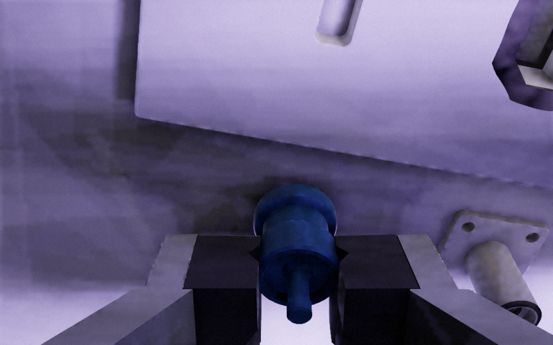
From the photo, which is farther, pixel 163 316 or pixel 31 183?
pixel 31 183

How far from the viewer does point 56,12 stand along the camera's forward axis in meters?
0.076

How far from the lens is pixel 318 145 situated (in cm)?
7.8

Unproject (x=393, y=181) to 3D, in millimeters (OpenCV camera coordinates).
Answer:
(20, 2, 92)

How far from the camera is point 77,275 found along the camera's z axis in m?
0.105

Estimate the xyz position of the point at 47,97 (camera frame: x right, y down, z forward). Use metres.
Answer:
(-0.036, -0.012, 0.084)

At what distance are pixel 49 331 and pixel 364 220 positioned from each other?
7.1 centimetres

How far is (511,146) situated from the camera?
79mm

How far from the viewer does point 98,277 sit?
10.5 centimetres

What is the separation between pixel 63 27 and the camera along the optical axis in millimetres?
77

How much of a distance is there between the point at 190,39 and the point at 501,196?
60 millimetres

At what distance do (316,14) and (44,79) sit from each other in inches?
1.70

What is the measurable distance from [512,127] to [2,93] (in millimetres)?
77

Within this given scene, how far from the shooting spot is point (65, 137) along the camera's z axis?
8.8 centimetres

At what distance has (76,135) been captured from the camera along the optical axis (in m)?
0.087

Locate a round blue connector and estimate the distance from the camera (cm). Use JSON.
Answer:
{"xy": [289, 210], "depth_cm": 8.3}

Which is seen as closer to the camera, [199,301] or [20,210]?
[199,301]
